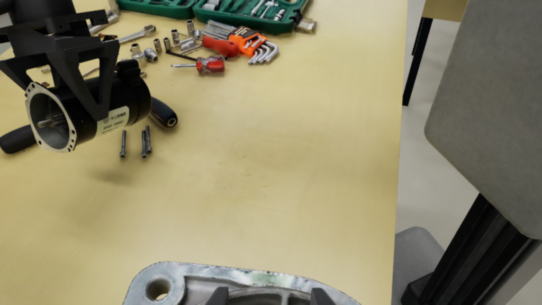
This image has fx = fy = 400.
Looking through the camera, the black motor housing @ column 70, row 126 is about 14.8 inches away.
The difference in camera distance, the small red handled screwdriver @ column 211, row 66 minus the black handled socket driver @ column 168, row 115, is 3.4 inches.
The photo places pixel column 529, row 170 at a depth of 13.1 inches.
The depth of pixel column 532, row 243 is 20.4 inches.
